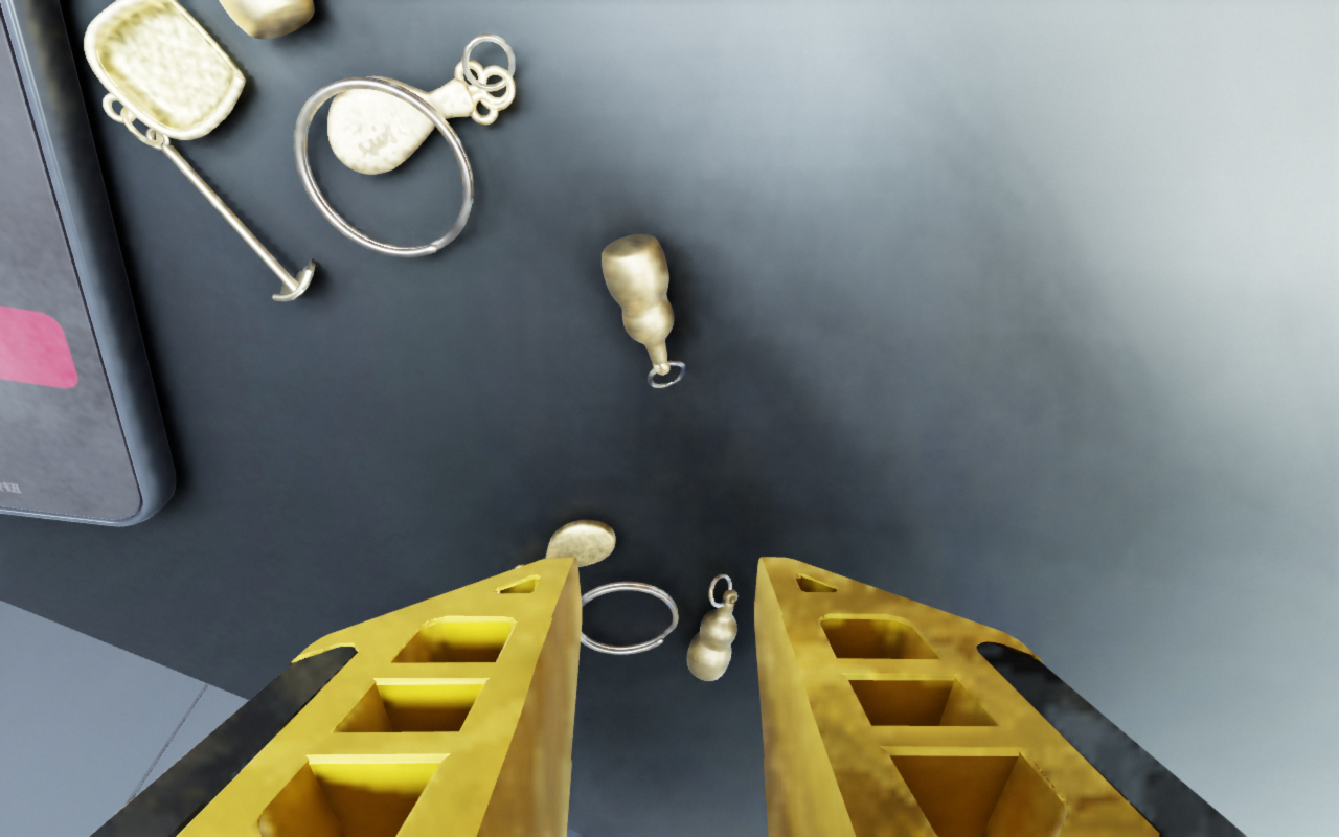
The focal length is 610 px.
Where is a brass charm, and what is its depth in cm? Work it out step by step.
Position in the image: (596, 543)
Edge pixels: (552, 536), (613, 548)
Size in pixels = sqrt((613 - 552)^2 + (548 - 536)^2) = 62 px
True size: about 1.5 cm
Depth = focal length * true size / size in pixels = 610 * 1.5 / 62 = 14.8 cm
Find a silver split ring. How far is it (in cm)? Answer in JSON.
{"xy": [586, 641], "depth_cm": 16.2}
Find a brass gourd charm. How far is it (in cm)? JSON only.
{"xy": [643, 300], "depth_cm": 10.6}
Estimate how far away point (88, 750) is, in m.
1.055
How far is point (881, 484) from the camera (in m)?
0.144
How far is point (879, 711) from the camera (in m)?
0.062
